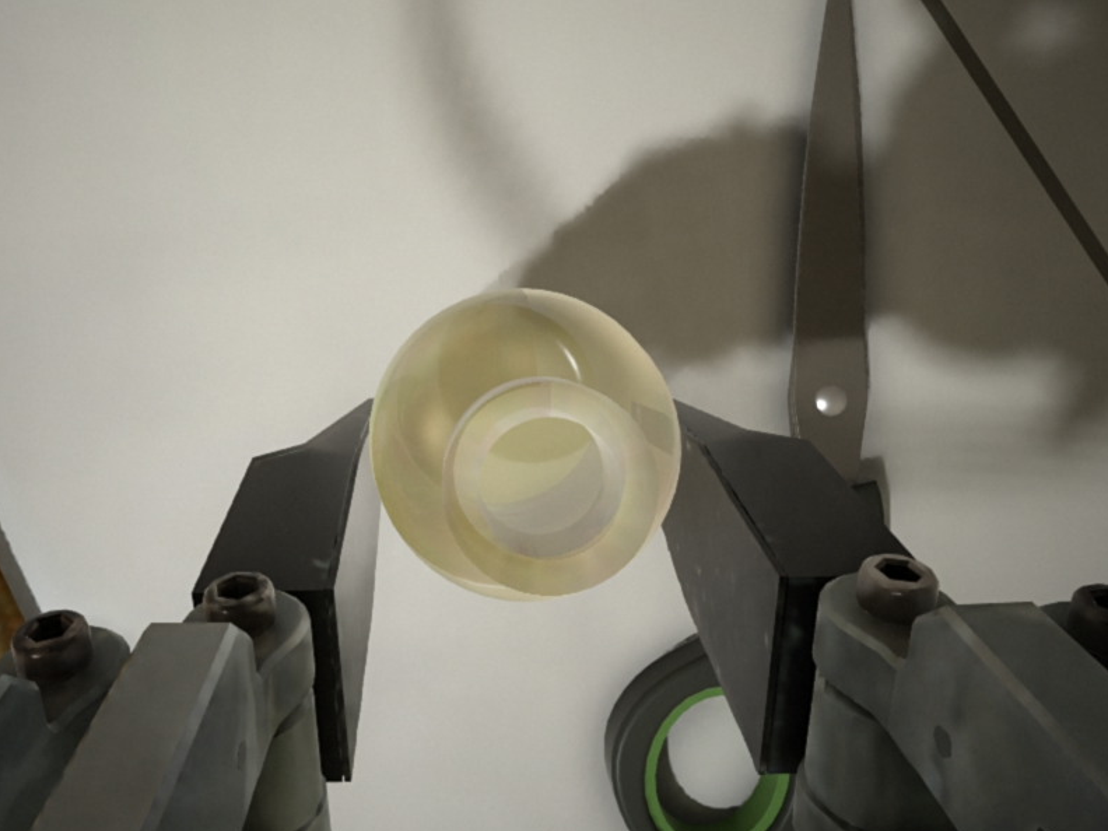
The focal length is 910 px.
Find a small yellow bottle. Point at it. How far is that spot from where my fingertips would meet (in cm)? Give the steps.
Where the fingertips would meet: at (508, 411), depth ≈ 13.4 cm
Small yellow bottle: at (476, 420), depth ≈ 7.6 cm
Forward = object depth − fingertip depth = 7.6 − 13.4 = -5.8 cm
Right of the fingertips ≈ -0.8 cm
Down from the fingertips ≈ -0.2 cm
Straight-line distance = √(forward² + right² + down²) = √((-5.8)² + (-0.8)² + (-0.2)²) = 5.9 cm
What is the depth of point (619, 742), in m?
0.172
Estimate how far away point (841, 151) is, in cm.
17.0
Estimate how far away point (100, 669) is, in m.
0.065
